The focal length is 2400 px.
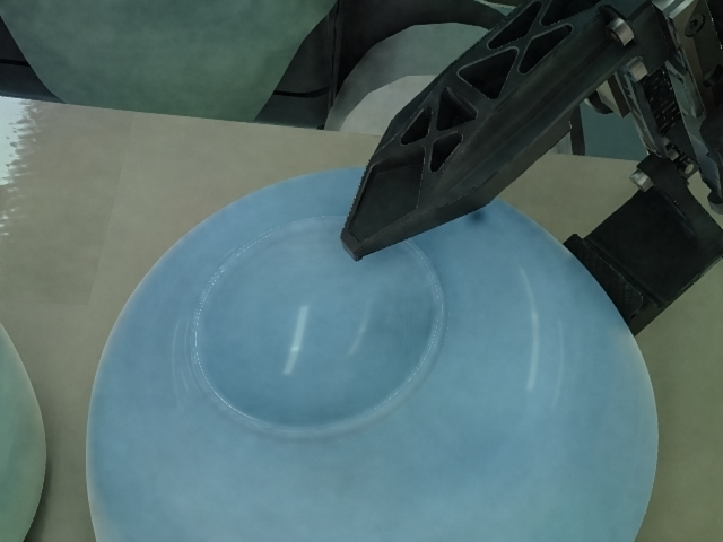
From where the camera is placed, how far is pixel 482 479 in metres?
0.498

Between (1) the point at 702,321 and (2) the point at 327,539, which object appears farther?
(1) the point at 702,321

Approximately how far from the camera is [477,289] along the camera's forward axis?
51.5 centimetres

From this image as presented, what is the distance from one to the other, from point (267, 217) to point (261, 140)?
0.126m

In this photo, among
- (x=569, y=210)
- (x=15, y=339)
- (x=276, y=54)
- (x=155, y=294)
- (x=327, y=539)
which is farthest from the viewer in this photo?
(x=276, y=54)

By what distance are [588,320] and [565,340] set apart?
1.2cm

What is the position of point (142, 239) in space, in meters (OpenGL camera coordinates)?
(-0.058, 0.008, -0.633)

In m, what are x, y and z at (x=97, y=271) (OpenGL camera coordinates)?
(-0.069, 0.000, -0.624)

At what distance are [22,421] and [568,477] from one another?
13.4cm

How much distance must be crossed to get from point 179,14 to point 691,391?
0.285 metres

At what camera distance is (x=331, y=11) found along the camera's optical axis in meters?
0.845

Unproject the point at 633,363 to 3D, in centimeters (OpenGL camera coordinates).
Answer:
(6.1, -2.1, -54.0)

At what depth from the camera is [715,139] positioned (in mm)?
514

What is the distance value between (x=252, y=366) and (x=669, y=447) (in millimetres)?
129

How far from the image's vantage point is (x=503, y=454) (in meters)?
0.500

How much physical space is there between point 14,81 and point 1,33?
28 millimetres

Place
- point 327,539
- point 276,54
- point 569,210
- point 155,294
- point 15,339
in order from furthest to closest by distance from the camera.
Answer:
point 276,54, point 569,210, point 15,339, point 155,294, point 327,539

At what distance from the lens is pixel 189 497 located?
507 mm

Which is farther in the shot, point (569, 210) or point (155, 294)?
point (569, 210)

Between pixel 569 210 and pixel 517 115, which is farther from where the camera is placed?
pixel 569 210

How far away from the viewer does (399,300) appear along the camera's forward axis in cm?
51.4

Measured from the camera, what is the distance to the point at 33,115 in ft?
2.179

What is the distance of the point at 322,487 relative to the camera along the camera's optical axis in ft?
1.631
